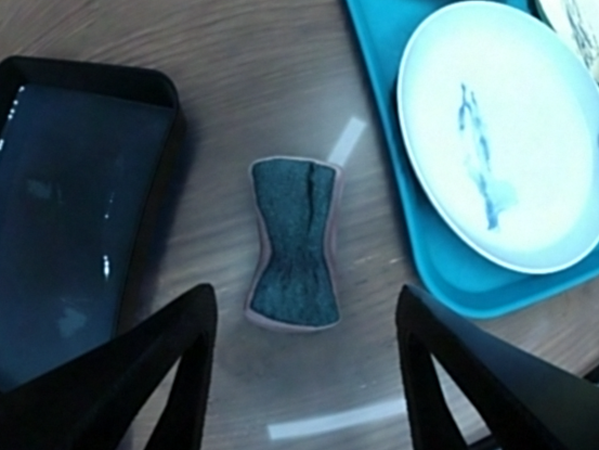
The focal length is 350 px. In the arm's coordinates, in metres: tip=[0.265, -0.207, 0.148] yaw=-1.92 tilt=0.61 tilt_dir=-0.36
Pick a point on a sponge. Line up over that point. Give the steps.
Sponge: at (286, 290)
Where the gripper would land: (307, 278)
Error right in the image ≈ -0.011 m
Error up in the image ≈ -0.006 m
Image right, in the arm's axes = (cos(yaw), sin(yaw)) = (cos(-1.92), sin(-1.92)) = (-0.342, -0.940)
Image up, in the arm's axes = (-sin(yaw), cos(yaw)) = (0.940, -0.342)
Move = error right × image right + error up × image up = -0.011 × (-0.342, -0.940) + (-0.006) × (0.940, -0.342) = (-0.002, 0.012) m
New position = tip + move = (0.265, -0.207) + (-0.002, 0.012) = (0.263, -0.195) m
Distance to move = √((-0.002)² + 0.012²) = 0.012 m
Lined up to begin with (within 0.02 m)? 0.012 < 0.02, so yes
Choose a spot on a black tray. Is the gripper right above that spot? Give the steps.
Black tray: at (88, 169)
Where the gripper would land: (307, 278)
Error right in the image ≈ -0.144 m
Error up in the image ≈ 0.060 m
Image right, in the arm's axes = (cos(yaw), sin(yaw)) = (cos(-1.92), sin(-1.92)) = (-0.342, -0.940)
Image up, in the arm's axes = (-sin(yaw), cos(yaw)) = (0.940, -0.342)
Move = error right × image right + error up × image up = -0.144 × (-0.342, -0.940) + 0.060 × (0.940, -0.342) = (0.106, 0.115) m
New position = tip + move = (0.265, -0.207) + (0.106, 0.115) = (0.371, -0.092) m
Distance to move = √(0.106² + 0.115²) = 0.156 m
Lined up (within 0.02 m)? 0.156 ≥ 0.02, so no
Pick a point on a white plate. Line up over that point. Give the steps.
White plate: at (493, 146)
Where the gripper would land: (307, 278)
Error right in the image ≈ 0.115 m
Error up in the image ≈ 0.079 m
Image right, in the arm's axes = (cos(yaw), sin(yaw)) = (cos(-1.92), sin(-1.92)) = (-0.342, -0.940)
Image up, in the arm's axes = (-sin(yaw), cos(yaw)) = (0.940, -0.342)
Move = error right × image right + error up × image up = 0.115 × (-0.342, -0.940) + 0.079 × (0.940, -0.342) = (0.035, -0.135) m
New position = tip + move = (0.265, -0.207) + (0.035, -0.135) = (0.300, -0.342) m
Distance to move = √(0.035² + (-0.135)²) = 0.139 m
Lined up to begin with (within 0.02 m)? 0.139 ≥ 0.02, so no
